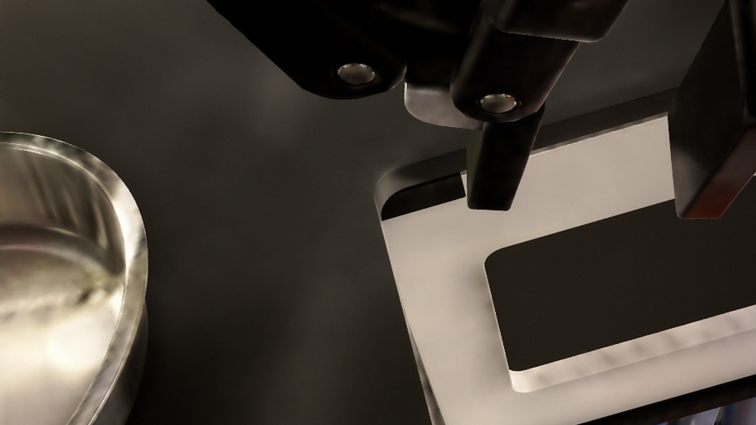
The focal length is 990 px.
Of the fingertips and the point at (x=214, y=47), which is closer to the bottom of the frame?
the fingertips
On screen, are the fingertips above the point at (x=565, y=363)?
yes
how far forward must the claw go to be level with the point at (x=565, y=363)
18 centimetres
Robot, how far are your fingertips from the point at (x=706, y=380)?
21 centimetres
